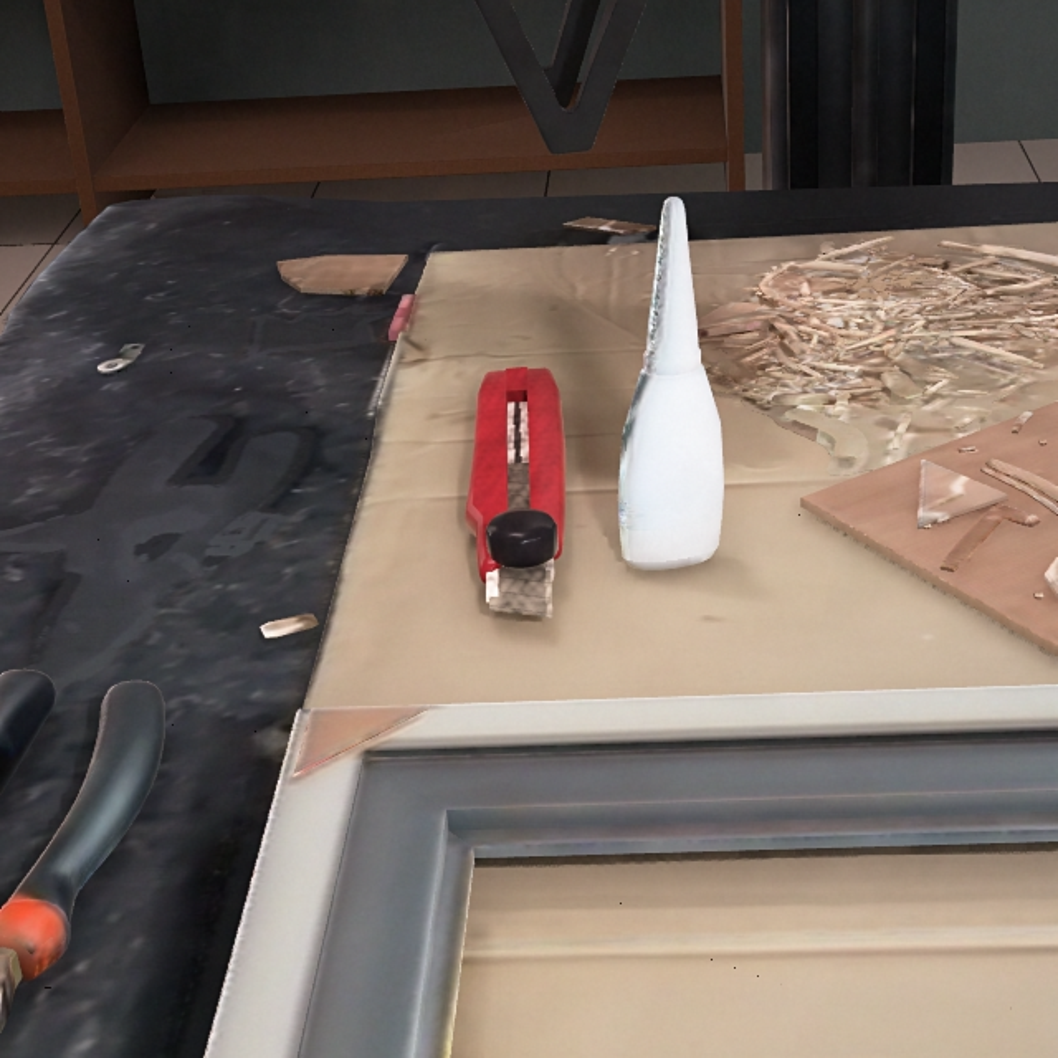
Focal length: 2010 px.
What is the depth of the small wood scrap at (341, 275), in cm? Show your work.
Real size ≈ 5.0 cm
Edges: (281, 275), (396, 275)
Apparent size = 396 − 281 = 115 px
Distance = focal length × real size ÷ apparent size = 2010 × 5.0 ÷ 115 = 87.4 cm
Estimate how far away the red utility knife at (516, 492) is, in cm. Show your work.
Real size ≈ 3.0 cm
Edges: (468, 492), (564, 492)
Apparent size = 564 − 468 = 96 px
Distance = focal length × real size ÷ apparent size = 2010 × 3.0 ÷ 96 = 62.8 cm
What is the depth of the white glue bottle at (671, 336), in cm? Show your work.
Real size ≈ 11.1 cm
Edges: (671, 197), (671, 568)
Apparent size = 568 − 197 = 371 px
Distance = focal length × real size ÷ apparent size = 2010 × 11.1 ÷ 371 = 60.1 cm
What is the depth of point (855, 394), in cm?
70.6
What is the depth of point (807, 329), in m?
0.743
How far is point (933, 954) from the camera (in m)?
0.444
